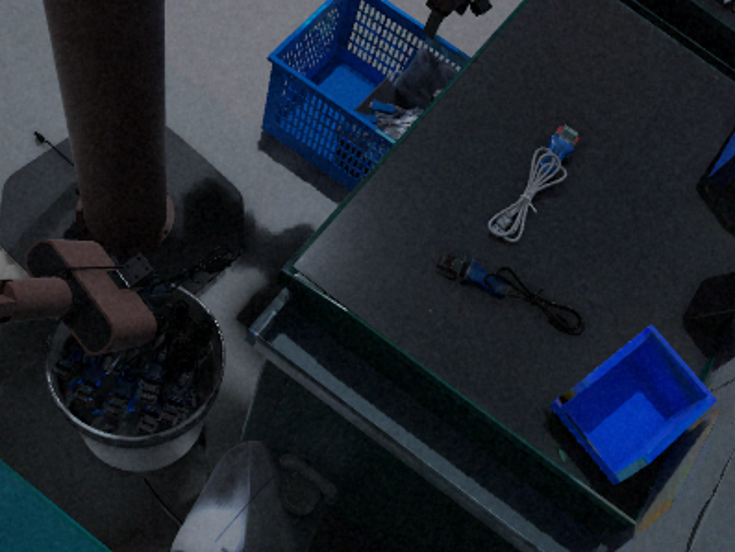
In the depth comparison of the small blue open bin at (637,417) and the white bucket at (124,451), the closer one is the small blue open bin.
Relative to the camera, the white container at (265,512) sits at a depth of 4.0 ft.
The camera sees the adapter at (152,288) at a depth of 3.4 ft.
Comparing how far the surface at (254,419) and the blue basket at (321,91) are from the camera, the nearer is the surface at (254,419).
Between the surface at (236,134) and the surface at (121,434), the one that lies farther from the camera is the surface at (236,134).
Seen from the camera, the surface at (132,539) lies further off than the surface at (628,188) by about 1.6 ft.
